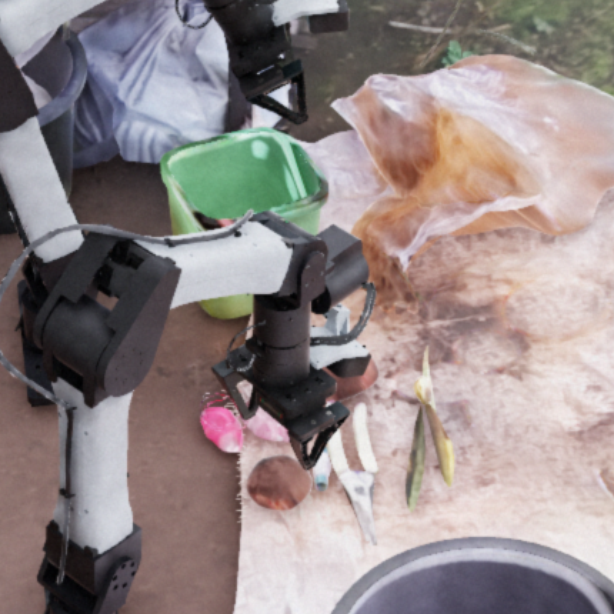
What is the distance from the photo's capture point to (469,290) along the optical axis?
2.580m

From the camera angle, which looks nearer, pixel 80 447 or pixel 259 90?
pixel 80 447

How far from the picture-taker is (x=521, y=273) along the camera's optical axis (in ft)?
8.543

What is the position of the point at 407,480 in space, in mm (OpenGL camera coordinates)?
(107, -184, -2346)

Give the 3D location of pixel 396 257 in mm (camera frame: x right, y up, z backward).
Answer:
(101, 56, -2520)

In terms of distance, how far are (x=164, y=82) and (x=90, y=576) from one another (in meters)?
0.802

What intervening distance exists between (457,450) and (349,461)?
0.391 ft

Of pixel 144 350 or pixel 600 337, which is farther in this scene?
pixel 600 337

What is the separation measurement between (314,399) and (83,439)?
0.979 ft

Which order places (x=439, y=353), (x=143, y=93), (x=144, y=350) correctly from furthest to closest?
1. (x=143, y=93)
2. (x=439, y=353)
3. (x=144, y=350)

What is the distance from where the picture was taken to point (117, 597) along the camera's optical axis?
210.3cm

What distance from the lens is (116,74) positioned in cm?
269.6

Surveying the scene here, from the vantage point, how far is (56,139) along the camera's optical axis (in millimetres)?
2601

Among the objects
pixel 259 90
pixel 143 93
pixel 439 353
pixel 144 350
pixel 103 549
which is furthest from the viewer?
pixel 143 93

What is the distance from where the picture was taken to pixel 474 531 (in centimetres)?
230.5

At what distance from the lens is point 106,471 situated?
2.020 m

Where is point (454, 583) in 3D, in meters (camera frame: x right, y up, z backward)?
(0.133, -0.249, -1.998)

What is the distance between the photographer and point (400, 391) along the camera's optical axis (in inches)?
96.89

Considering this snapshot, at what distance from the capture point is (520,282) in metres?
2.591

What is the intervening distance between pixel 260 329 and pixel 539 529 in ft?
1.264

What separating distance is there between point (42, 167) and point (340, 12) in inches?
13.75

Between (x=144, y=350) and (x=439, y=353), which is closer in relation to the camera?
(x=144, y=350)

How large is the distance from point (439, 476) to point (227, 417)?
238 millimetres
